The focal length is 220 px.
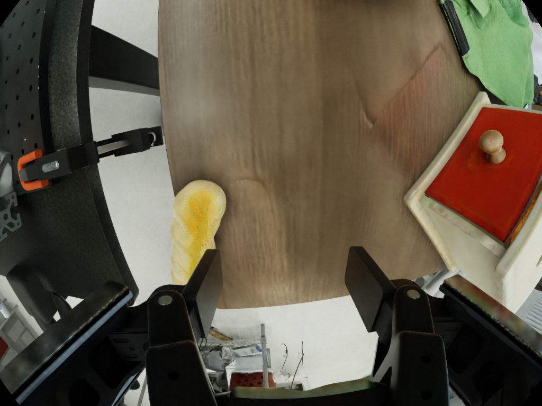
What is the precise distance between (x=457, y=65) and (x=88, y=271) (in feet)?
1.330

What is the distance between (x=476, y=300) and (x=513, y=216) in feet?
0.288

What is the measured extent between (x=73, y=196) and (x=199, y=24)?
16.8 centimetres

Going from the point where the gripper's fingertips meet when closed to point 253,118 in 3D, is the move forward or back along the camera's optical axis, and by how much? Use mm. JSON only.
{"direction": "forward", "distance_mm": 27}

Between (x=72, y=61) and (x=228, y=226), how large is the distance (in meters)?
0.187

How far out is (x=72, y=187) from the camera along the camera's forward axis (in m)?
0.135

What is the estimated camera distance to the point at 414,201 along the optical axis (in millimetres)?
157

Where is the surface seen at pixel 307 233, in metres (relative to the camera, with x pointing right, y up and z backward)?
(0.028, -0.024, -0.169)

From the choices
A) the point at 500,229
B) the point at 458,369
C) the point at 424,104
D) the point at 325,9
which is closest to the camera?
the point at 458,369

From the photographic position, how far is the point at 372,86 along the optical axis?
0.130 m

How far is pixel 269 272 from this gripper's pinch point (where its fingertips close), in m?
0.079

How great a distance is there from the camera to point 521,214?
70mm

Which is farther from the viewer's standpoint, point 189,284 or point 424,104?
point 424,104

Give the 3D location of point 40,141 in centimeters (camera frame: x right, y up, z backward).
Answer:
(-18.5, 4.9, -10.5)

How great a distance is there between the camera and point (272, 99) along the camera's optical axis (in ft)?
0.429

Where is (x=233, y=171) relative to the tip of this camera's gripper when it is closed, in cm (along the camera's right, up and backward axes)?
(-3.2, 5.0, -3.9)

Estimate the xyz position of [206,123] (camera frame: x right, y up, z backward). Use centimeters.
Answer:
(-4.2, 5.1, -13.3)

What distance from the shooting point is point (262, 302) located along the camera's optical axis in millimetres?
194

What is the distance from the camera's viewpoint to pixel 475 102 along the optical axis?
130mm

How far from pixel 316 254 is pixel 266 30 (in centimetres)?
17.0

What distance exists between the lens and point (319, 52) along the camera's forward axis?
0.120 metres

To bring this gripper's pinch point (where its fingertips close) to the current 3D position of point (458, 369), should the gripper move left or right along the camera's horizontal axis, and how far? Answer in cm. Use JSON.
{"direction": "right", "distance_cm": 5.7}

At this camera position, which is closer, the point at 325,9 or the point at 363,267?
the point at 363,267

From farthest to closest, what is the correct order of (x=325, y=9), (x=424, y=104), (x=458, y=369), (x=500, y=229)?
(x=424, y=104) → (x=325, y=9) → (x=500, y=229) → (x=458, y=369)

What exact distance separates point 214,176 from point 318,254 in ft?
0.340

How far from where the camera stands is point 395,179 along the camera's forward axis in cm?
15.8

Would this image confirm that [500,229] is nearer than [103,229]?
Yes
